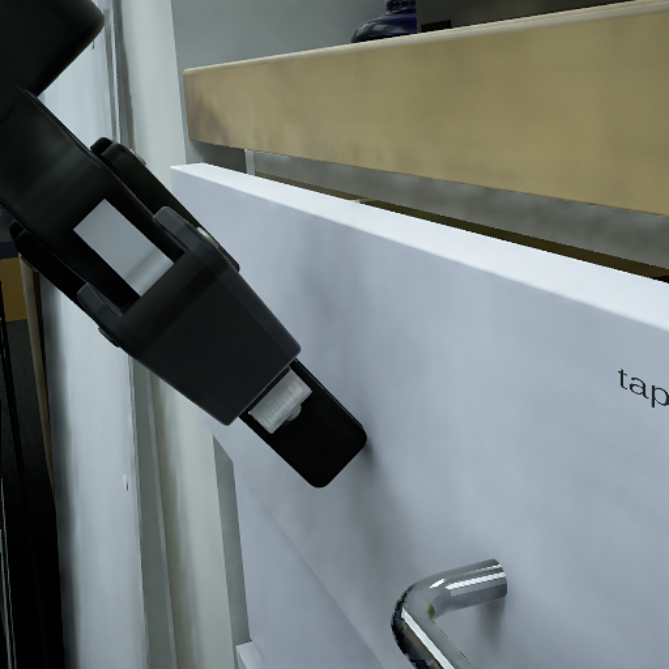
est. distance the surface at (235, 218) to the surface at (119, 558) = 515 mm
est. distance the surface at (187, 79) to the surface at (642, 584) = 402 mm
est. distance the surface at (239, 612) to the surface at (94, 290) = 439 mm
